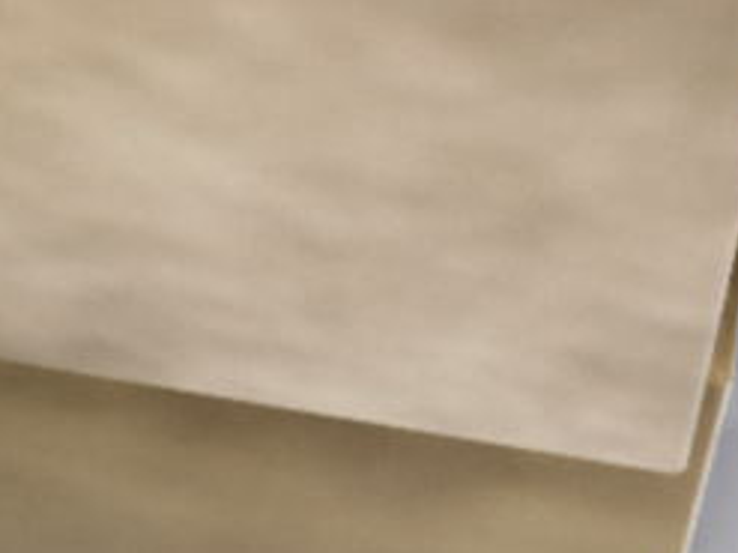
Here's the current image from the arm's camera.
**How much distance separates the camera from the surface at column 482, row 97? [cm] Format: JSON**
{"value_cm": 37.2}

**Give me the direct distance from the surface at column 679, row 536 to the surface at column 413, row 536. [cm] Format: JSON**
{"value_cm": 9.3}

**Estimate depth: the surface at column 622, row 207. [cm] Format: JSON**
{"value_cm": 39.8}

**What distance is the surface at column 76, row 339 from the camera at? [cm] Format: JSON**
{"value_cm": 52.0}

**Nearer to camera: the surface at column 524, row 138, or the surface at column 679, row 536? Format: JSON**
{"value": "surface at column 524, row 138"}

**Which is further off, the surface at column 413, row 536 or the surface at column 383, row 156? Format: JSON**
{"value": "surface at column 413, row 536"}

